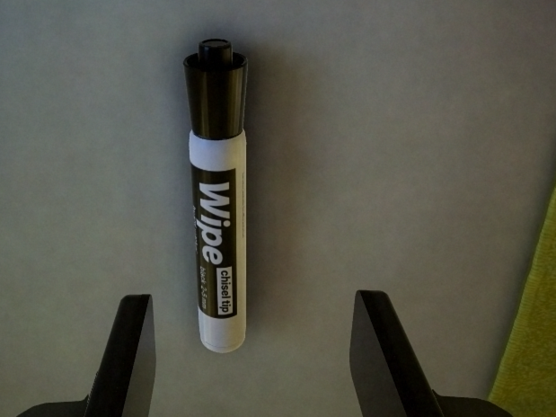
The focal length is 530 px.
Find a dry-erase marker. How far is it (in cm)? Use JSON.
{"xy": [226, 183], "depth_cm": 16.9}
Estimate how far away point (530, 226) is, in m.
0.205
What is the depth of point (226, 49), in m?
0.153
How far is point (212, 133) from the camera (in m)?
0.161
